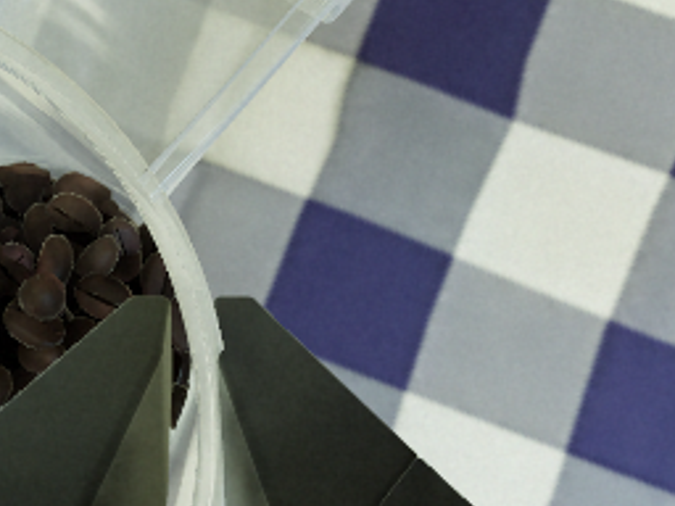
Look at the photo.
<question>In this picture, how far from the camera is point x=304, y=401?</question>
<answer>0.063 m</answer>
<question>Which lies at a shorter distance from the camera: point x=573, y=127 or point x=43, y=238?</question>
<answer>point x=43, y=238</answer>
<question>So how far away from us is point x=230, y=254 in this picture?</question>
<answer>0.233 m</answer>
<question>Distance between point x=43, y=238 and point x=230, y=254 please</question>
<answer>0.101 m</answer>
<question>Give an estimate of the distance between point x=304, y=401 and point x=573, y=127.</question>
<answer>0.193 m</answer>
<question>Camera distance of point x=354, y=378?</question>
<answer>0.236 m</answer>
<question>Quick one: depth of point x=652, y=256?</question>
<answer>0.241 m</answer>
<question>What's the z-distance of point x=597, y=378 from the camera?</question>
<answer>0.240 m</answer>
